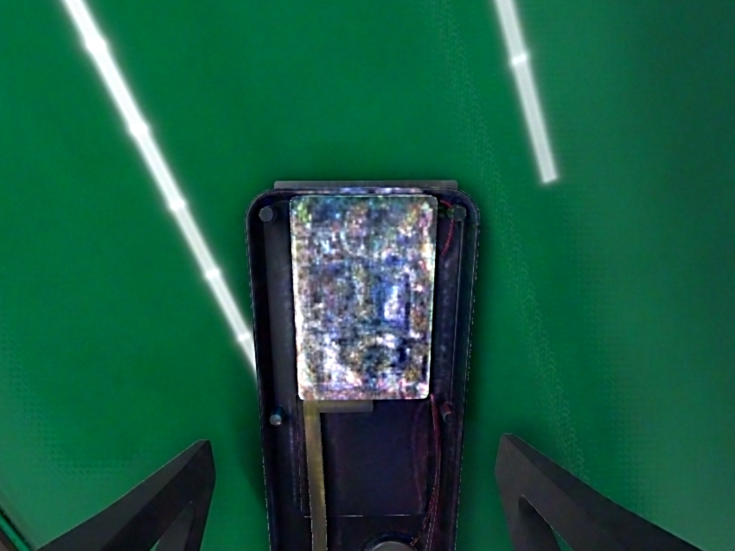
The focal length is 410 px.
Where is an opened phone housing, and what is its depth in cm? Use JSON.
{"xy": [334, 446], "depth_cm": 11.5}
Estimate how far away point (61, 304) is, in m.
0.110
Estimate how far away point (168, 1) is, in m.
0.091
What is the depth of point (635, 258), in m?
0.109
